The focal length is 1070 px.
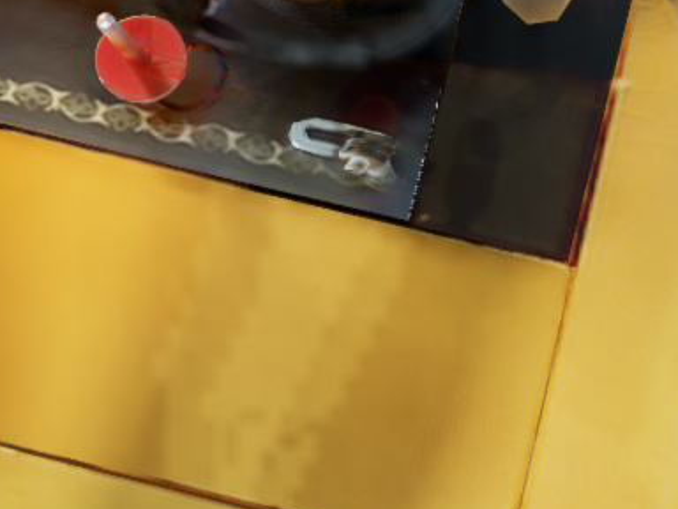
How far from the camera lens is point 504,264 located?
1.039 feet

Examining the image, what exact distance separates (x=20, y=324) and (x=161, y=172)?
0.201ft

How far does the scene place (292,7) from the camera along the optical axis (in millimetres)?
305

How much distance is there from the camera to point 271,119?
1.059 ft

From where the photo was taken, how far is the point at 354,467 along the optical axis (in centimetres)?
31.5

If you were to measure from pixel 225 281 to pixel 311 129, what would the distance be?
0.172 ft

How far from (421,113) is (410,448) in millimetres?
99

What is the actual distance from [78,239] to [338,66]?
0.308ft

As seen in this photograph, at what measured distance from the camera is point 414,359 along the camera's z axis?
0.316 meters

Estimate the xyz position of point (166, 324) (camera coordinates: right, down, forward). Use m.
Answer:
(-0.051, 0.021, 0.323)

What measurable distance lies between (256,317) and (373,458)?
0.054 m

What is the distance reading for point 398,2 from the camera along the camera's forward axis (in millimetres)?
311

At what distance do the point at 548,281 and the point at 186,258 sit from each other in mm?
108

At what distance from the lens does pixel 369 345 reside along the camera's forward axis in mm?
318

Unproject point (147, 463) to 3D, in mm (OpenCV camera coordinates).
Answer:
(-56, 61, 320)

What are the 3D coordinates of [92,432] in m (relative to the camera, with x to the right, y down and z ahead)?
(-0.072, 0.052, 0.322)

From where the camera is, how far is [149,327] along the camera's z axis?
32.4 cm

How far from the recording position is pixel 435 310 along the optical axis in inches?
12.49
